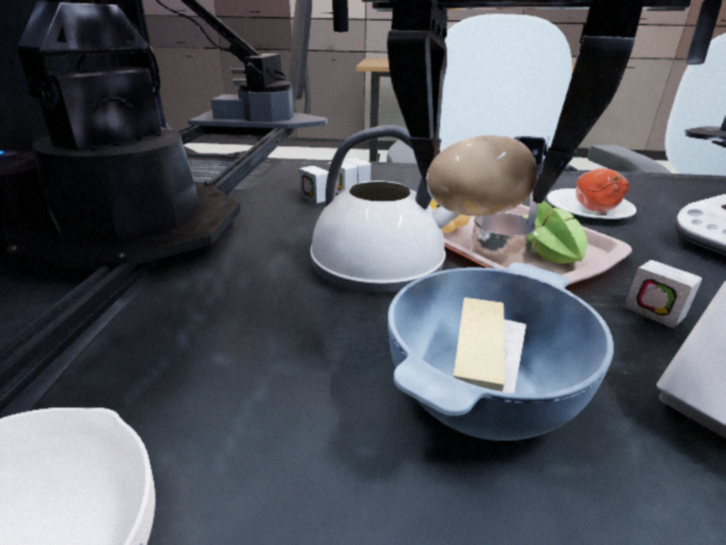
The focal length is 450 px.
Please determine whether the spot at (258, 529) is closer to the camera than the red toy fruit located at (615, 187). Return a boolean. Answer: true
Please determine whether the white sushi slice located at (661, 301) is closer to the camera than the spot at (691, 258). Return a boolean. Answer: true
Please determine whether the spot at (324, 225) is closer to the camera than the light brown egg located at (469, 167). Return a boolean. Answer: false
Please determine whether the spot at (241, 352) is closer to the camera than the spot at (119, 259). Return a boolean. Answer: true
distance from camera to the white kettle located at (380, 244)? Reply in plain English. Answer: The camera sees the white kettle located at (380, 244) at a depth of 35 cm.
